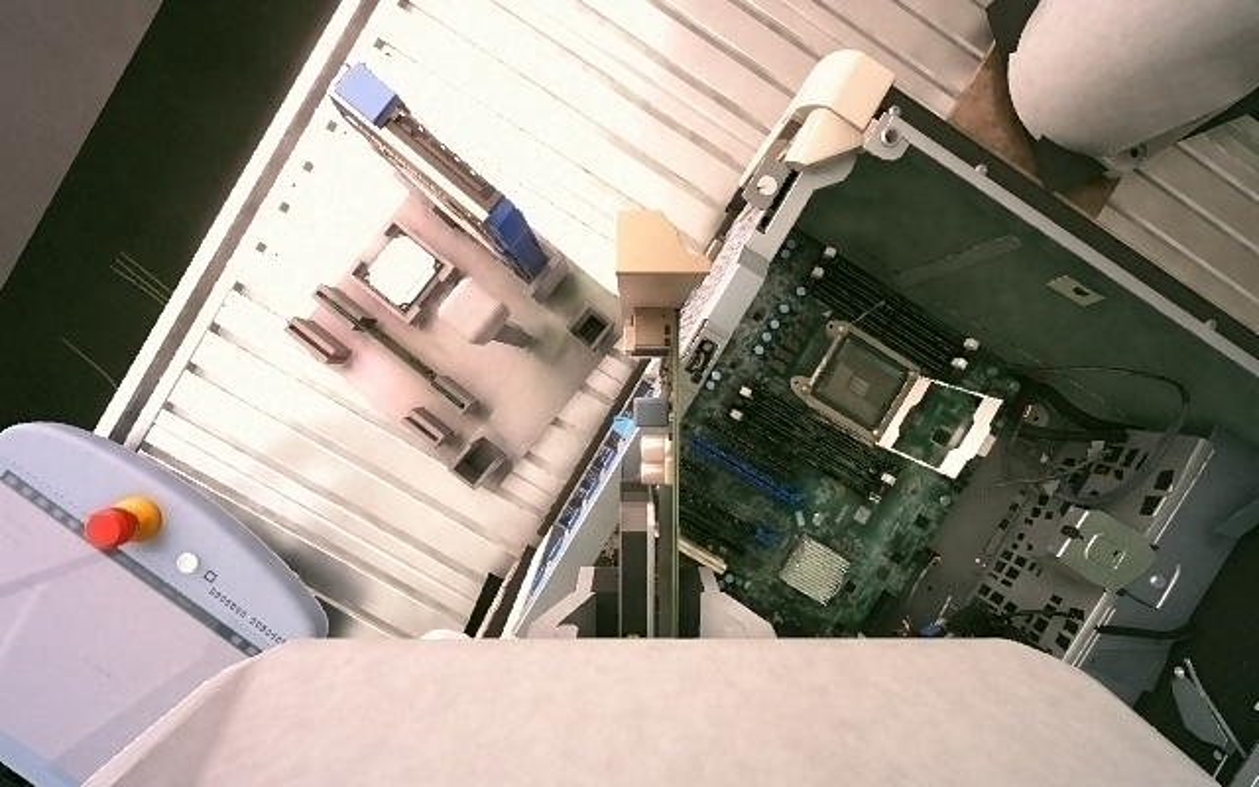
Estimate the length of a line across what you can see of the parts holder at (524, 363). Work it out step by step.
Physical span ≈ 21.8 cm
Edges: (364, 246), (562, 408)
Span in the image = sqrt((562 - 364)^2 + (408 - 246)^2) = 256 px
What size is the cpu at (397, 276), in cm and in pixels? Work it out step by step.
Physical span ≈ 5.2 cm
Edges: (383, 295), (422, 247)
Span in the image = sqrt((422 - 383)^2 + (295 - 247)^2) = 62 px
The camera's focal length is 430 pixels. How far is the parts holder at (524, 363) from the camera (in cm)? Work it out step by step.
Depth = focal length * physical span / span in the image = 430 * 21.8 / 256 = 36.6 cm
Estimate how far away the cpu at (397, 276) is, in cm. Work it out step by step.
Depth = focal length * physical span / span in the image = 430 * 5.2 / 62 = 36.1 cm
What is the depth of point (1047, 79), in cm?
34.8
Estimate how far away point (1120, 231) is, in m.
0.403
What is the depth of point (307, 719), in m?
0.086
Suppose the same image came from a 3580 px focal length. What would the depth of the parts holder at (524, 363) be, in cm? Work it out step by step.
Depth = focal length * physical span / span in the image = 3580 * 21.8 / 256 = 304.9 cm
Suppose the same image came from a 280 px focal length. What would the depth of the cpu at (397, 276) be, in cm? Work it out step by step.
Depth = focal length * physical span / span in the image = 280 * 5.2 / 62 = 23.5 cm
